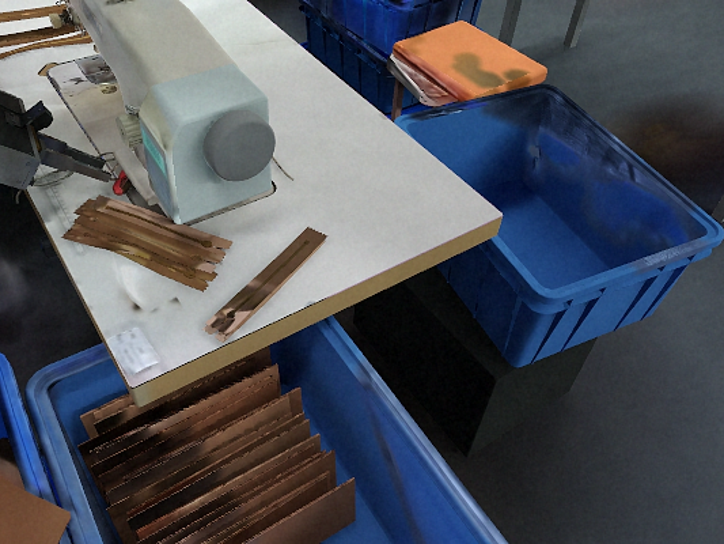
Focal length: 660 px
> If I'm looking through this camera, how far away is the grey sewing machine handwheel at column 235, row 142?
0.69m
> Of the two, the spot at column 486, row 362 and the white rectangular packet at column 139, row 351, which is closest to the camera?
The white rectangular packet at column 139, row 351
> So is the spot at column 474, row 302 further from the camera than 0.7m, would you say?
Yes
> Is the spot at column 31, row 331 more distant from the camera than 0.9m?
Yes
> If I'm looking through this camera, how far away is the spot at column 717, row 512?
1.46m
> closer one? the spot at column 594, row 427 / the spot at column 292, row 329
The spot at column 292, row 329
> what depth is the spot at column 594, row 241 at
1.52m
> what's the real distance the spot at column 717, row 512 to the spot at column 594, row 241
0.64m
